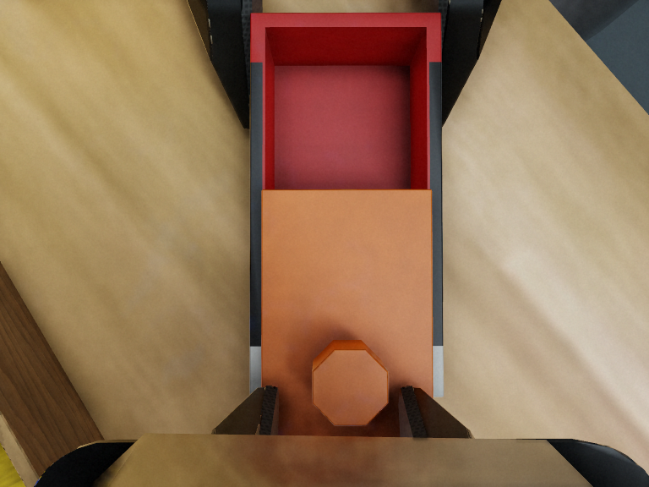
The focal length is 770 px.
Q1. Is the spot at 237,478 in excess of 2 cm from the lens? Reply YES or NO.
A1. YES

Q2. which of the spot at 531,445 and the spot at 436,342 does the camera see from farther away
Tell me briefly.
A2. The spot at 436,342 is further away.

Q3. How far do you reckon the spot at 531,445 is from the spot at 237,478? Tell me briefly.
A3. The distance is about 1.7 cm.

Q4. From this vantage point, how far off is the spot at 619,322? Tell me briefly.
A4. Depth: 18.3 cm.

Q5. What's the depth of the spot at 464,90 in this frame? Tell me briefly.
A5. Around 18.5 cm.

Q6. I need to know: is the spot at 193,358 over 10 cm from the camera? Reply YES or NO.
A6. YES

Q7. How far off is the spot at 448,215 from the spot at 619,322? Tell me briefly.
A7. Approximately 4.8 cm.

